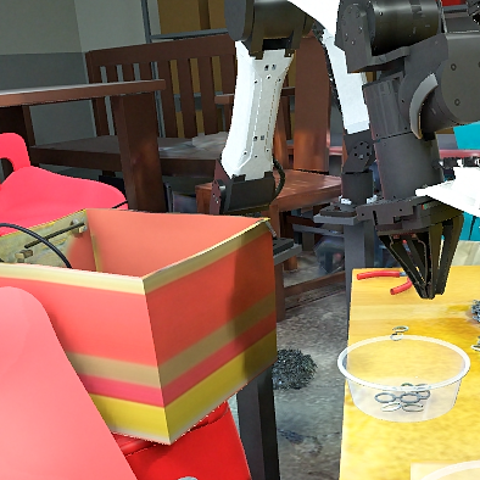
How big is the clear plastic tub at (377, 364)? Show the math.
Real size ≈ 9.8 cm
Edge pixels: (345, 378), (461, 378)
Size in pixels = 461 - 345 = 116 px
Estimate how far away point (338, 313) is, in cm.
226.3
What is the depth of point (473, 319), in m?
0.823
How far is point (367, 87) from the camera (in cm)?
62.6
